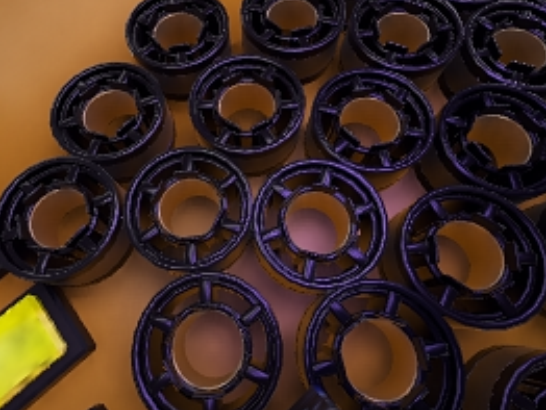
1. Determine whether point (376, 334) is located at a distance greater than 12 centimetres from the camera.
No.
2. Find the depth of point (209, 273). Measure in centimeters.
6.4
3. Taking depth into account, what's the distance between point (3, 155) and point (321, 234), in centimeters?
8.3
